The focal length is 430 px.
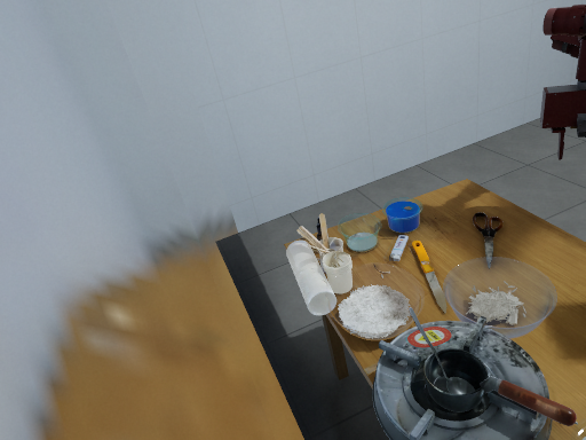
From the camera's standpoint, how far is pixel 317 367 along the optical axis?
142.5 cm

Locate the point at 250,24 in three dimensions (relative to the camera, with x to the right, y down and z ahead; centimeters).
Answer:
(-18.2, -82.9, 182.7)

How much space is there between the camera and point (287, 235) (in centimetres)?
212.9

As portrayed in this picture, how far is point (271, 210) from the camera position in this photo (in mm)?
2259

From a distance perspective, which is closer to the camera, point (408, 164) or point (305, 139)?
point (305, 139)

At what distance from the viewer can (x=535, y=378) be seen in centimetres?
63.6

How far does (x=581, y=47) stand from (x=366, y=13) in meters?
1.269

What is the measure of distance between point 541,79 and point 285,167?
5.433 ft

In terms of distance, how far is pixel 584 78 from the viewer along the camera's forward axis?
0.920 meters

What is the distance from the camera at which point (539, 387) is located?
0.622 meters

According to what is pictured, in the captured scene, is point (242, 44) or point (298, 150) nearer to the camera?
point (242, 44)

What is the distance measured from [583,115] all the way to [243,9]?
1.356 m

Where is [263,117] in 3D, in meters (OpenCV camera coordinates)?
(-0.137, -0.482, 2.025)

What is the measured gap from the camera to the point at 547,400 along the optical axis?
55.3 centimetres

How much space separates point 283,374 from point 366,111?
1387mm

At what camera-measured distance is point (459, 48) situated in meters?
2.252

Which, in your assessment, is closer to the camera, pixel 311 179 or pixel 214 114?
pixel 214 114
